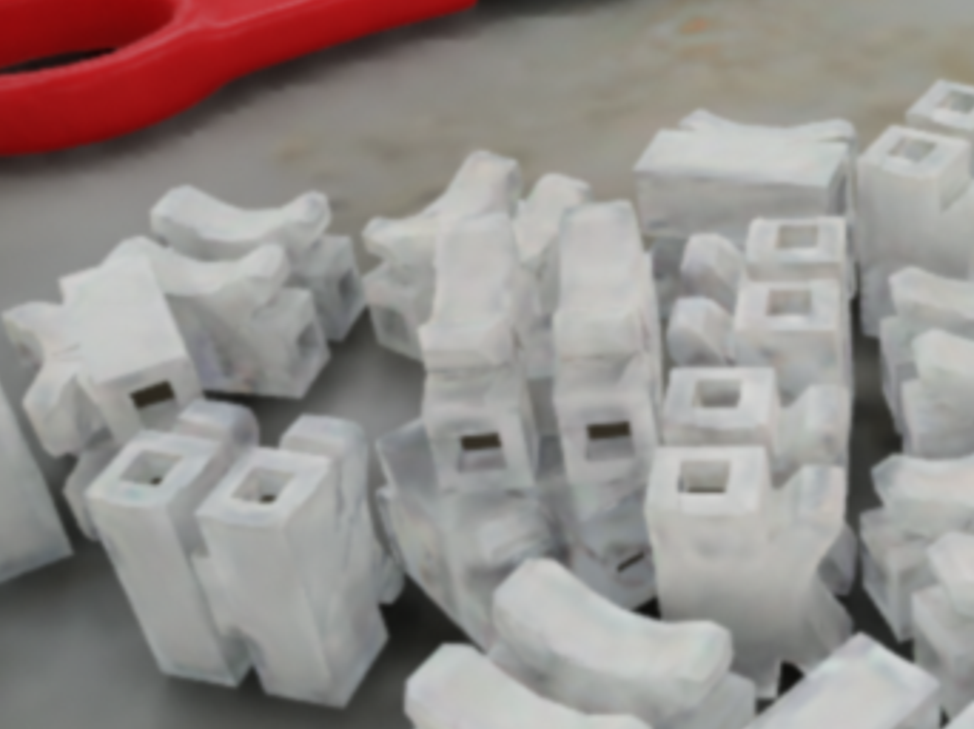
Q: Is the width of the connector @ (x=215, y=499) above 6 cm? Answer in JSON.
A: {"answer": false}
